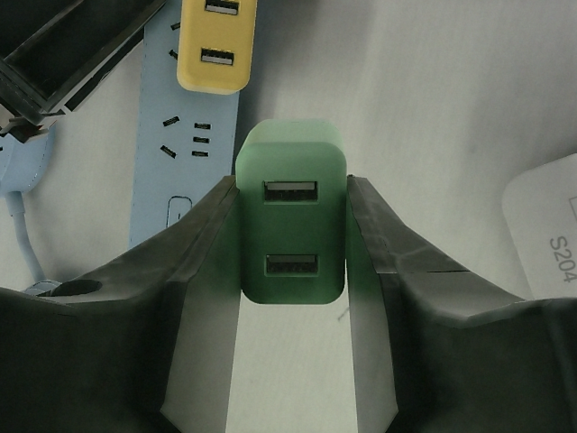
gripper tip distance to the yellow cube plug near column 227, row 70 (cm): 8.6
